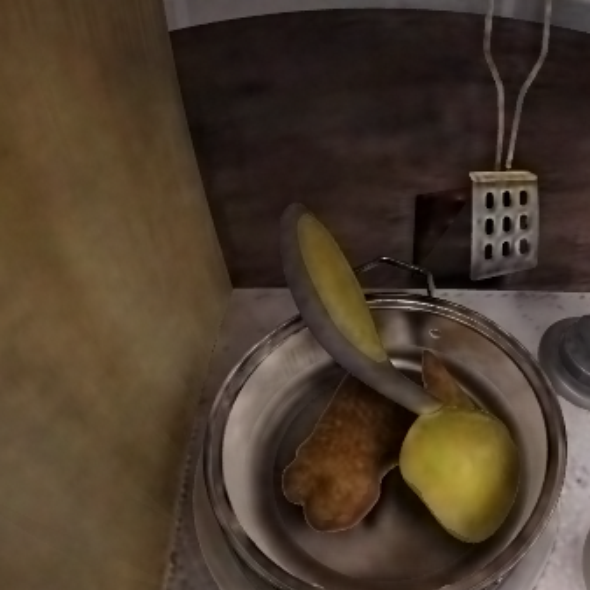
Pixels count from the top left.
depth of the silver hanging slotted spatula located at (478,270) - 0.160 metres
less depth (the surface at (447,359) vs the surface at (379,372)) - The surface at (379,372)
true distance the surface at (573,335) to the silver hanging slotted spatula located at (478,270) - 0.056 metres
